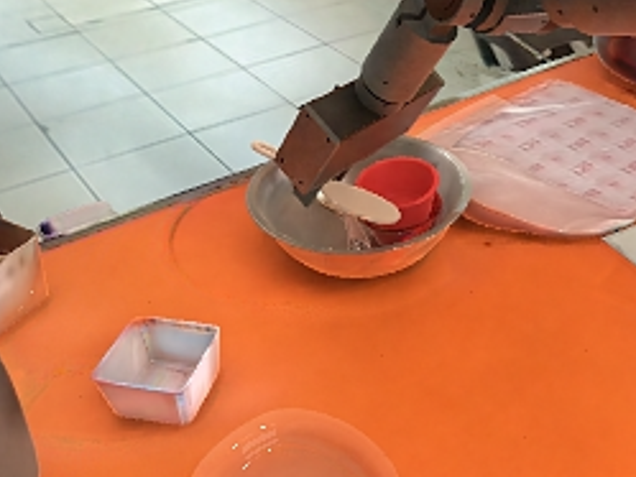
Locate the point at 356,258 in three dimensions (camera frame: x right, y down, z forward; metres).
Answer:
(0.039, 0.020, 0.805)

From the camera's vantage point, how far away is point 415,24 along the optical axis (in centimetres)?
63.9

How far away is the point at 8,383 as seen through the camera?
14.34 inches

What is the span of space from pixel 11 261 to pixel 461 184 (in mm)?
447

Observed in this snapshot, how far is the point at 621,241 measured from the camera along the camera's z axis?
2.852 feet

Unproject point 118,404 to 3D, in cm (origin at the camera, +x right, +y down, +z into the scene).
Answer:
(-16.3, 14.0, 72.9)

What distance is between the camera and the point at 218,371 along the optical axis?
773 mm

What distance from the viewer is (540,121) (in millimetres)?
1110

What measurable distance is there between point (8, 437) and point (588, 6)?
399 millimetres

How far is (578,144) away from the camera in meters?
1.051

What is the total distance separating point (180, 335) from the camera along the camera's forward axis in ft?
2.528

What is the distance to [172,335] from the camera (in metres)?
0.773

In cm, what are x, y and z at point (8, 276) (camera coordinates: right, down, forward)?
(-28.6, 3.6, 83.6)

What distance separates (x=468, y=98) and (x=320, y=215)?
362mm

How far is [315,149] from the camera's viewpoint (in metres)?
0.707
